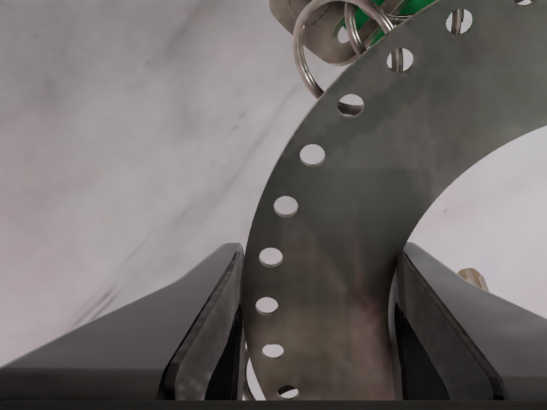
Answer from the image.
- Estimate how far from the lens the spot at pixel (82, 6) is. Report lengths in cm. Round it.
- approx. 26 cm
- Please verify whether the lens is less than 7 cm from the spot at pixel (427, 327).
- no
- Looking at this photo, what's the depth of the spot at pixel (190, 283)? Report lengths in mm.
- approx. 123 mm
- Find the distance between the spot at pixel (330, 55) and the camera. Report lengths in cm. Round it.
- approx. 14 cm
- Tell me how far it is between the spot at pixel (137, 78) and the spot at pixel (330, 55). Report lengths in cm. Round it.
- approx. 15 cm
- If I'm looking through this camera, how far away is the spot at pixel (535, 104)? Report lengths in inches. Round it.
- approx. 5 in
